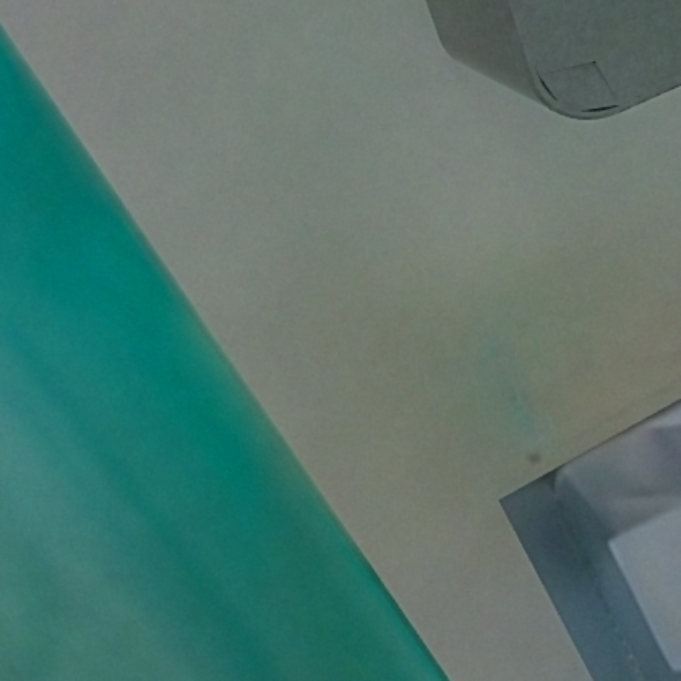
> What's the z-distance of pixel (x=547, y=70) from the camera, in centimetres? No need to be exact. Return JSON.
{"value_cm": 59}
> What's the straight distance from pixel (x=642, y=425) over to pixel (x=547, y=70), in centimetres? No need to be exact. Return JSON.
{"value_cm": 58}
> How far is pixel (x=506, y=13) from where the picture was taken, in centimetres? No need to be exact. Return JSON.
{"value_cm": 57}
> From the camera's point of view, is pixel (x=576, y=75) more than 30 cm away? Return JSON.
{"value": true}
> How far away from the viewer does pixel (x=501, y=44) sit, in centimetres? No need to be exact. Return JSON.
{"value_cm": 61}
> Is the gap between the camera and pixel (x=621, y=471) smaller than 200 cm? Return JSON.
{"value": true}
